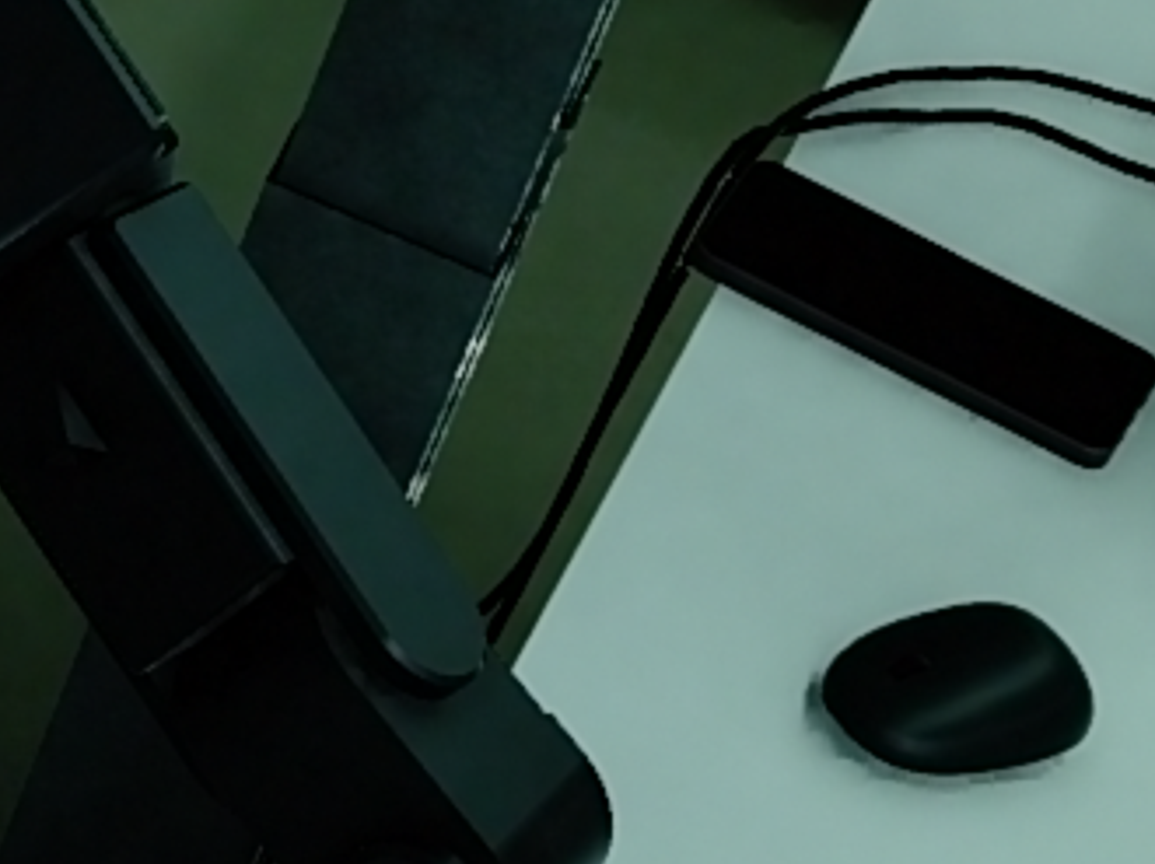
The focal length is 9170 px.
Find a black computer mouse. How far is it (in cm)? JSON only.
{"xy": [936, 701], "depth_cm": 290.5}
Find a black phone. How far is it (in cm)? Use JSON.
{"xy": [827, 239], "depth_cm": 313.2}
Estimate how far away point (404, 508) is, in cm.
236.1
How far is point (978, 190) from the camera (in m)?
3.206
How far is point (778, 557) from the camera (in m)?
2.988
